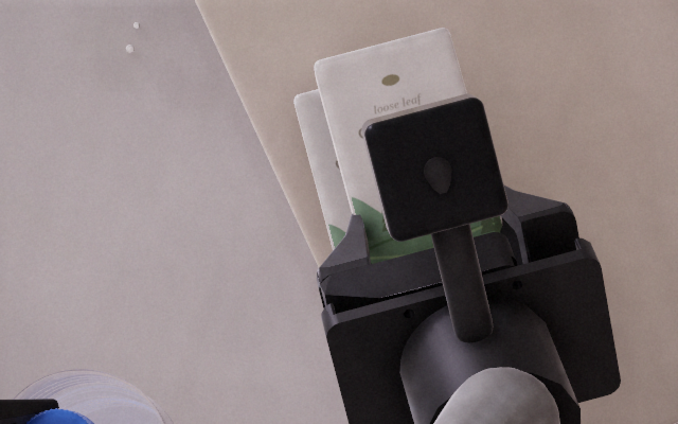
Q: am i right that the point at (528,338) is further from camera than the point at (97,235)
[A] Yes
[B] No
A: B
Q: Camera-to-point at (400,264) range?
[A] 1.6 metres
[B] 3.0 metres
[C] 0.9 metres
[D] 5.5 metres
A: C
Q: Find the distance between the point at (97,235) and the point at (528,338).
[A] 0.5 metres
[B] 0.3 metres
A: A
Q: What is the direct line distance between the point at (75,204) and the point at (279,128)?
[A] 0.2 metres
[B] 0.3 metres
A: B
